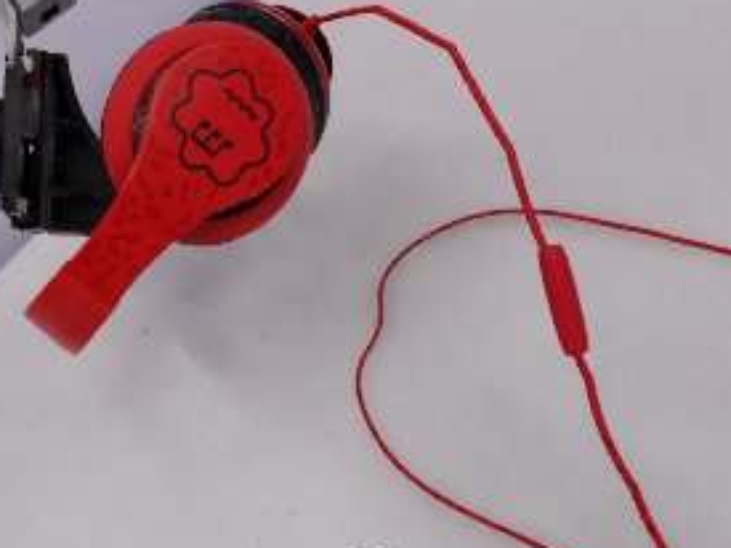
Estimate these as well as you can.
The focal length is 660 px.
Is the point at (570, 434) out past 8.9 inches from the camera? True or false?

true

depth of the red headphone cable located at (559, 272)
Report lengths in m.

roughly 0.251 meters

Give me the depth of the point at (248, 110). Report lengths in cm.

roughly 25.3 centimeters

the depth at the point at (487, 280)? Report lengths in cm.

roughly 40.9 centimeters

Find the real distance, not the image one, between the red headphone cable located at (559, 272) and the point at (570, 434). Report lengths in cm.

roughly 12.0 centimeters

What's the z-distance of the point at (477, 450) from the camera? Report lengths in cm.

roughly 34.9 centimeters

